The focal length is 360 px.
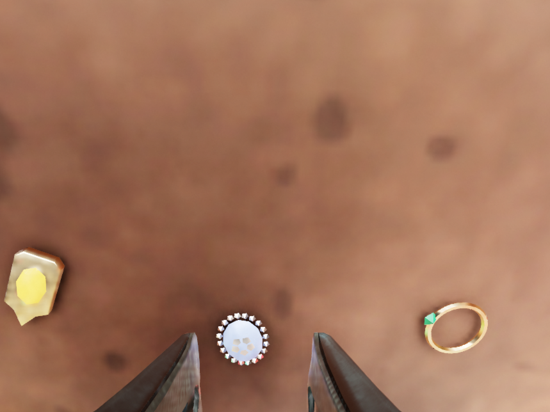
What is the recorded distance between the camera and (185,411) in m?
0.079

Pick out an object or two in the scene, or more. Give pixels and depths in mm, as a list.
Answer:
- gold ring (461, 348): 114 mm
- blue oval cameo pendant (239, 337): 105 mm

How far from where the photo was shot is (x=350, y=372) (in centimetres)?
6.8

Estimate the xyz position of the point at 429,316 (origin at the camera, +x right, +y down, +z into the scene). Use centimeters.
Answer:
(4.6, 3.3, 10.9)

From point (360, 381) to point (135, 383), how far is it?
0.040 m

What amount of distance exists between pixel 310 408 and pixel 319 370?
0.017 meters

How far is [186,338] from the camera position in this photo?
8.5cm

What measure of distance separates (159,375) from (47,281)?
2.06 inches

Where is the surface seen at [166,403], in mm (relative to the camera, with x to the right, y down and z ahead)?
(-18, 33, 60)

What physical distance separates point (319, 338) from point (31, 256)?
7.7cm

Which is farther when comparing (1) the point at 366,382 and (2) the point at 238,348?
(2) the point at 238,348

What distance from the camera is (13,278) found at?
0.096 meters

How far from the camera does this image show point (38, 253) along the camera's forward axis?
0.313ft

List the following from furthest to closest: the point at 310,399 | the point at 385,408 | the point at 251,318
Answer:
the point at 251,318 > the point at 310,399 > the point at 385,408

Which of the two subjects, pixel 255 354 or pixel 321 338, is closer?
pixel 321 338

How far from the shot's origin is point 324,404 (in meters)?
0.065

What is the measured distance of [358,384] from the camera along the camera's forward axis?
0.064m

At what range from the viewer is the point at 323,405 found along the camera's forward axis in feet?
0.217
